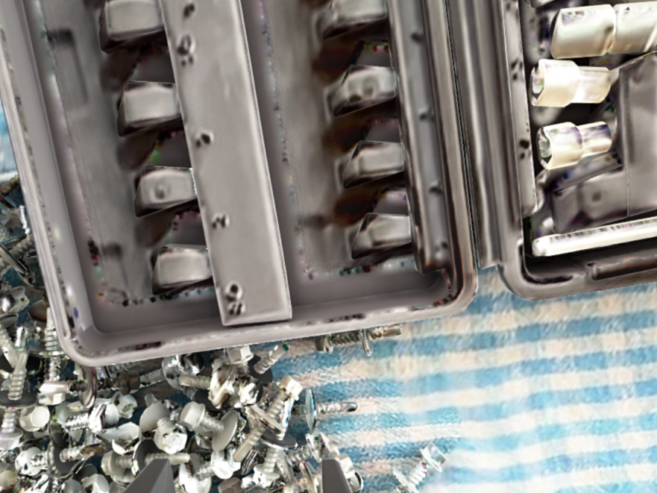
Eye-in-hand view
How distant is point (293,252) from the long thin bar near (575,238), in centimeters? 8 cm.
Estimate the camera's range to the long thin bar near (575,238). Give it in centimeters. 16 cm.
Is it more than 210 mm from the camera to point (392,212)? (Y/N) N.
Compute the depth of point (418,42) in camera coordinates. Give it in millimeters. 150 mm.
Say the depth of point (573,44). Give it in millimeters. 147 mm.
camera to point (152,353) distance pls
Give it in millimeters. 152 mm.
